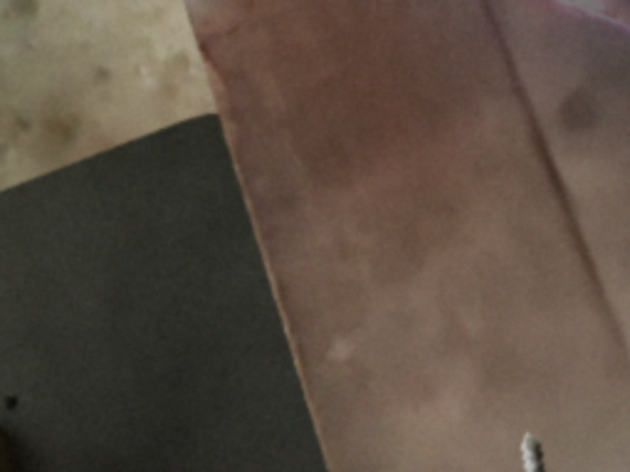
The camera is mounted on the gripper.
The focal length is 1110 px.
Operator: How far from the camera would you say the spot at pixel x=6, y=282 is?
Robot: around 937 millimetres
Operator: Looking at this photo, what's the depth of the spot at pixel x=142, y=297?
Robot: around 906 millimetres
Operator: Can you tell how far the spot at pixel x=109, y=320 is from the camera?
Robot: around 908 millimetres
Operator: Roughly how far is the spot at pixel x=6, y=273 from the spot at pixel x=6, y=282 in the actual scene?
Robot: around 8 millimetres
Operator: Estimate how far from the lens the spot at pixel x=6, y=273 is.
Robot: around 940 millimetres
